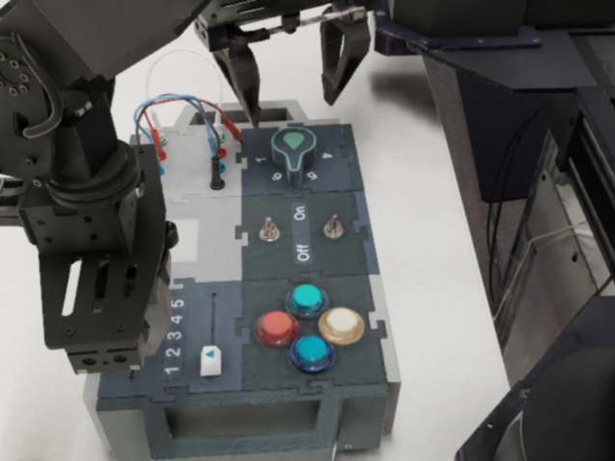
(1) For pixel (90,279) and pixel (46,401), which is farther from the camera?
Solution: Pixel (46,401).
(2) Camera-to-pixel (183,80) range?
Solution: ~89.8 centimetres.
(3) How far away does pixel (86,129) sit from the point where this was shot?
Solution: ~30.4 centimetres.
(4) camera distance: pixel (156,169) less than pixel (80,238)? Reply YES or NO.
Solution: NO.
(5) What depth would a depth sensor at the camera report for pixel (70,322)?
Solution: ~32.1 centimetres.
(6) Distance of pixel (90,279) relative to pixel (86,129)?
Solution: ~8.0 centimetres.
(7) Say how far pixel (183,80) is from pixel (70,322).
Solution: ~62.8 centimetres.
